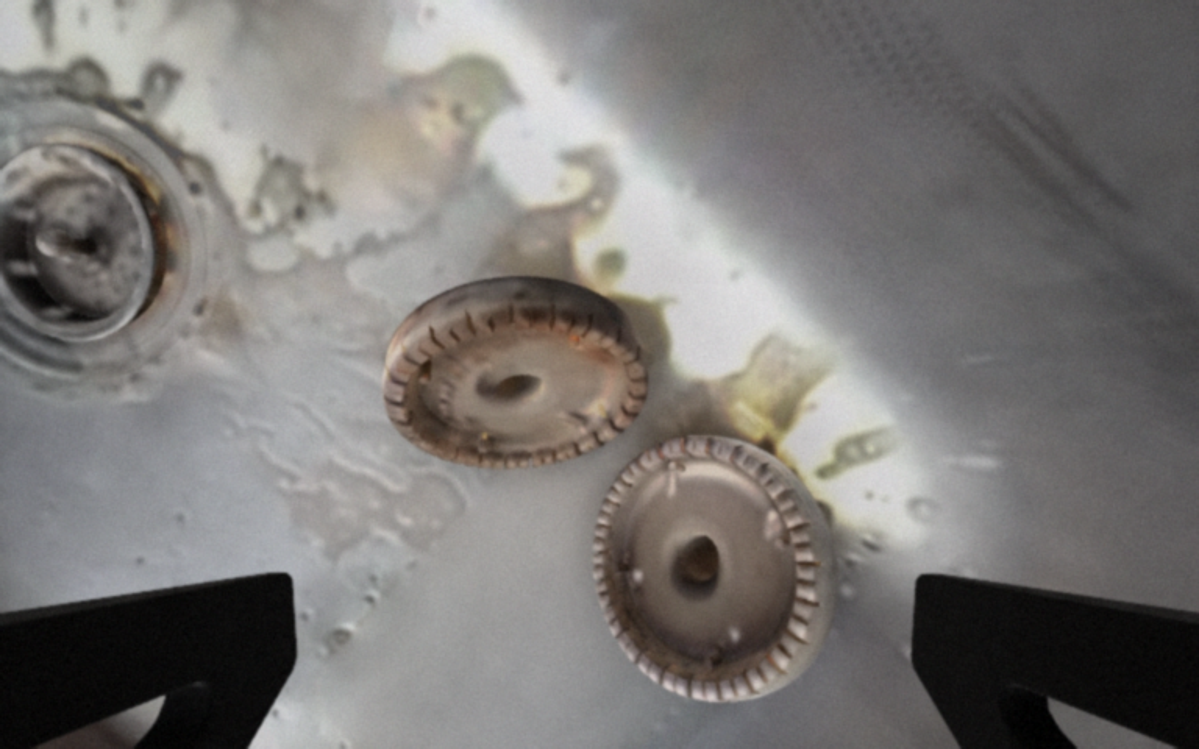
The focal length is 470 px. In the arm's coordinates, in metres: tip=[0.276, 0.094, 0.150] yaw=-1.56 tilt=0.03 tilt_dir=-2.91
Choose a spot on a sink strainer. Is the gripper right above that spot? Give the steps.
Sink strainer: pixel (77, 212)
Spot straight below the gripper: (599, 445)
Offset right in the picture ≈ -0.176 m
Offset up in the picture ≈ 0.079 m
Picture right, in the arm's axes = (cos(yaw), sin(yaw)) = (cos(-1.56), sin(-1.56)) = (0.011, -1.000)
Picture up, in the arm's axes = (-sin(yaw), cos(yaw)) = (1.000, 0.011)
Move = offset right * picture right + offset up * picture up = -0.176 * (0.011, -1.000) + 0.079 * (1.000, 0.011) = (0.077, 0.177) m
Goal = tip + move = (0.276, 0.094) + (0.077, 0.177) = (0.353, 0.271) m
Length of the move = sqrt(0.077^2 + 0.177^2) = 0.193 m
Lined up (within 0.02 m)? 0.193 >= 0.02, so no
